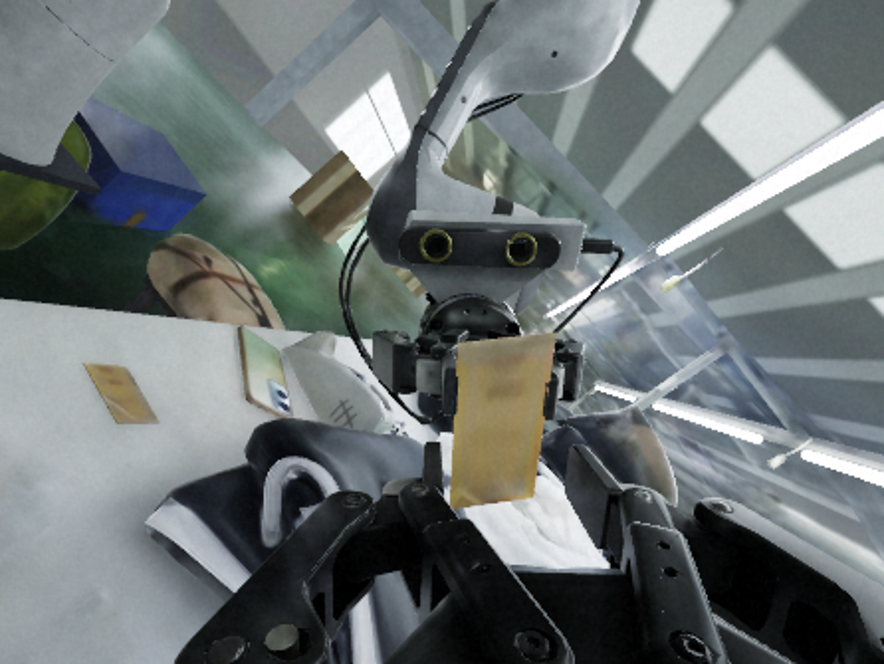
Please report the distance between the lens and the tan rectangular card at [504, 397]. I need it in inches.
6.9 inches
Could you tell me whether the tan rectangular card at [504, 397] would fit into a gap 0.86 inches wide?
no
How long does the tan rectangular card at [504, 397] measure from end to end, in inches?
3.0 inches
